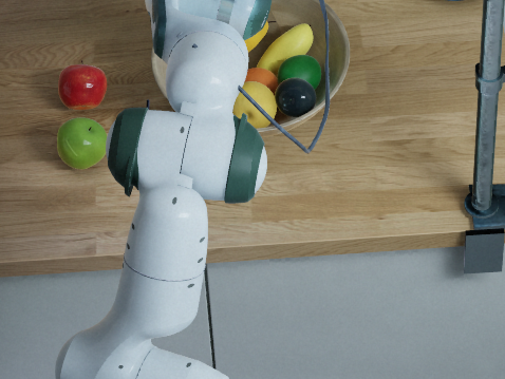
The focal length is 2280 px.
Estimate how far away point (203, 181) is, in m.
3.047
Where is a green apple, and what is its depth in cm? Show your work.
Position in the image: (74, 139)
Edges: (81, 117), (81, 169)
Apparent size = 169 - 117 = 52 px
Actual size ~ 8.4 cm
Depth = focal length * actual size / apparent size = 2280 * 8.4 / 52 = 368.3 cm
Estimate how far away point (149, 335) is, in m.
3.045
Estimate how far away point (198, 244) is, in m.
3.016
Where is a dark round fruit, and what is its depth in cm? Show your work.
Position in the image: (297, 95)
Edges: (274, 97), (315, 97)
Apparent size = 315 - 274 = 41 px
Actual size ~ 6.5 cm
Depth = focal length * actual size / apparent size = 2280 * 6.5 / 41 = 361.5 cm
